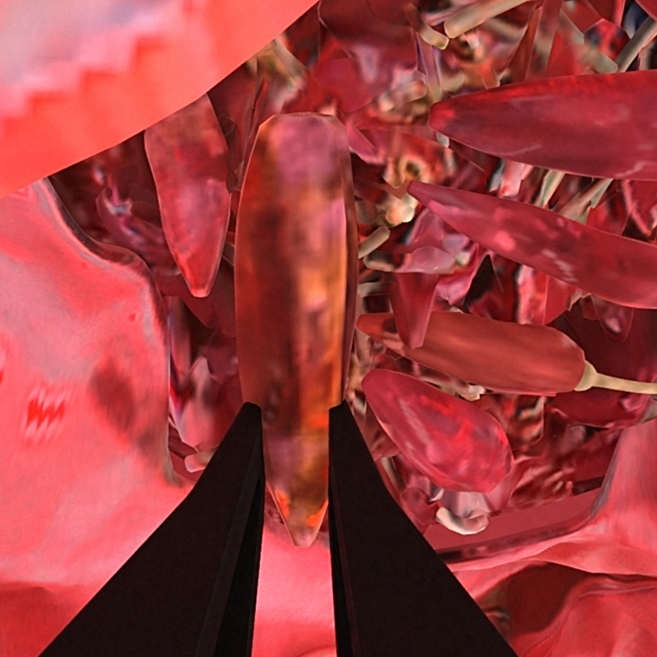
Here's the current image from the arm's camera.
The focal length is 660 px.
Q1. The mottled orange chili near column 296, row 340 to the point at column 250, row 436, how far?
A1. 1.9 cm.

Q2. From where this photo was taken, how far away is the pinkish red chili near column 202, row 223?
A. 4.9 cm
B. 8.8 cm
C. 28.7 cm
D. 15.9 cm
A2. D.

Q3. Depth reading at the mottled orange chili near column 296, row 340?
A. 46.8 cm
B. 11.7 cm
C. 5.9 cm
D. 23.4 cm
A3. B.

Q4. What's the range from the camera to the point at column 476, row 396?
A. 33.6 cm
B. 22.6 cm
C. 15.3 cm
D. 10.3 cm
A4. B.

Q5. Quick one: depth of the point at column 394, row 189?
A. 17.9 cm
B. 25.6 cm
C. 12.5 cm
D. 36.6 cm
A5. A.

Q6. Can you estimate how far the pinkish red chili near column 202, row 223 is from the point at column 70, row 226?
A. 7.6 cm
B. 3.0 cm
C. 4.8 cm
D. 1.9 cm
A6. B.

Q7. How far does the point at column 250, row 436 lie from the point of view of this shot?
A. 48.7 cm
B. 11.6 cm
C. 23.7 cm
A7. B.

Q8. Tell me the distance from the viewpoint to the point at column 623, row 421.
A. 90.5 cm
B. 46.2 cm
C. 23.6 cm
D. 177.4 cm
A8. C.

